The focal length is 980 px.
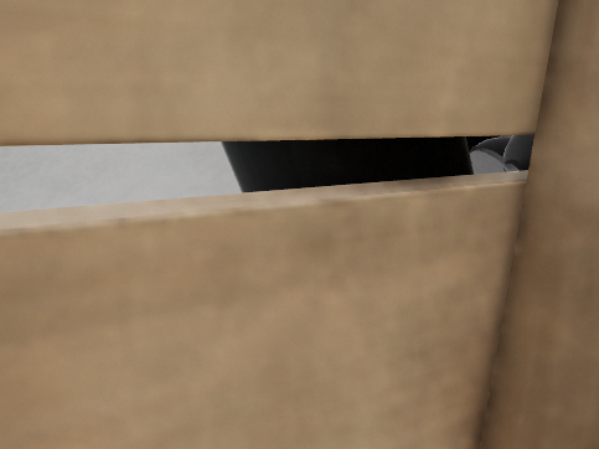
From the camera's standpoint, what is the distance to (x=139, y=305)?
11.5 centimetres

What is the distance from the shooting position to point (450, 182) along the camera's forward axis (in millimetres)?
168

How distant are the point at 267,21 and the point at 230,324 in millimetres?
39

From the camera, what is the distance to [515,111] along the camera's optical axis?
0.567 feet

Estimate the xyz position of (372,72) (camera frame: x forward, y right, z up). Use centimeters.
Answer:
(13.8, 1.0, 2.1)

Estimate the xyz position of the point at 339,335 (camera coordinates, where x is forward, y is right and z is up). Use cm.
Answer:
(14.8, 0.6, -1.7)

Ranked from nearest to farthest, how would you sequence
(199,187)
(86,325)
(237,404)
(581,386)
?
(86,325) < (237,404) < (581,386) < (199,187)

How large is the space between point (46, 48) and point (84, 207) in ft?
0.074

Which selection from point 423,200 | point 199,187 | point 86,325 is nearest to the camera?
point 86,325

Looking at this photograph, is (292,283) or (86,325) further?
(292,283)

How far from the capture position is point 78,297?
0.353 feet

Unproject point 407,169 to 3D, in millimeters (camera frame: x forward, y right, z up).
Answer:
(174, 19, 10)

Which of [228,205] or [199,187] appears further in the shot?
[199,187]

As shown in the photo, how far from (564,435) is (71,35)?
12.4cm

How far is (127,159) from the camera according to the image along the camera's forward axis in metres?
1.010

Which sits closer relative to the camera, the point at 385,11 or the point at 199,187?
the point at 385,11

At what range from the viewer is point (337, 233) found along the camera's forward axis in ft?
0.465

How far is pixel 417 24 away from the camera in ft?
0.473

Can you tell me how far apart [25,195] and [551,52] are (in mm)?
905

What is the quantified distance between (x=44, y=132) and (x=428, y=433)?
0.338 ft

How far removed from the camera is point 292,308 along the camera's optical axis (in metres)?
0.137

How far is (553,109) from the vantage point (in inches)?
7.00
